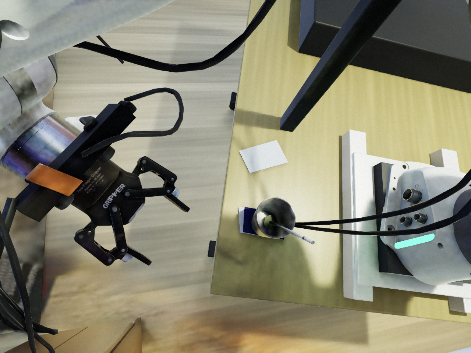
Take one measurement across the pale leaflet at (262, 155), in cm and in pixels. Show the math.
Actual span ≈ 5.2 cm
Edge pixels: (260, 144), (266, 168)
Span in pixels = √((266 − 260)² + (168 − 144)²) = 25 px
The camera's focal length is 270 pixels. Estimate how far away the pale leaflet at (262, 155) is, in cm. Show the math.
Distance from the camera = focal length × actual span ÷ span in pixels = 270 × 5.2 ÷ 25 = 56.2 cm
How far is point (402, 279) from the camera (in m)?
0.479
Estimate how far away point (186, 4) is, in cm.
172.7
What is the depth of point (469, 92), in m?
0.704
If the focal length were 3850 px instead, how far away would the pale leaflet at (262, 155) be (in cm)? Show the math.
Distance from the camera = focal length × actual span ÷ span in pixels = 3850 × 5.2 ÷ 25 = 800.8 cm
